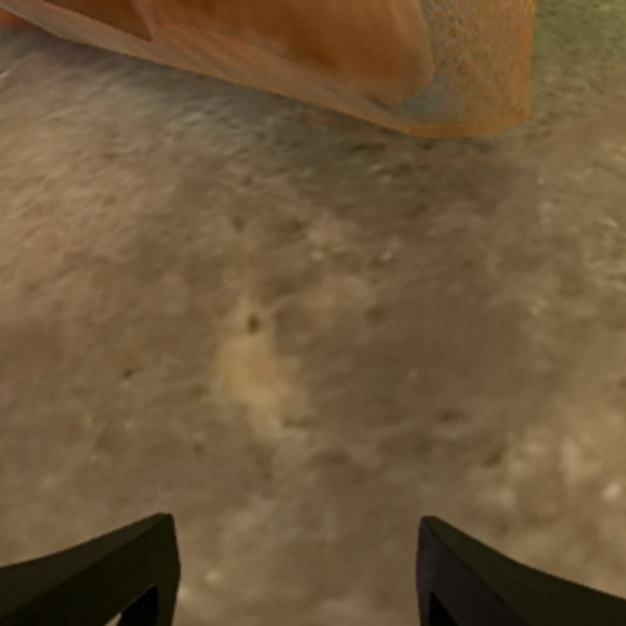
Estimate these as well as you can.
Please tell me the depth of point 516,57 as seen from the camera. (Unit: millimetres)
470
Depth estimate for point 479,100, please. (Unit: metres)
0.484
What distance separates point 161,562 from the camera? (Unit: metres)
0.089
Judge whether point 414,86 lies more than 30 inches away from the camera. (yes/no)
no
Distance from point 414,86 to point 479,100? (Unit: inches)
2.9
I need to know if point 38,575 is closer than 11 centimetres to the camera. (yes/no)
yes
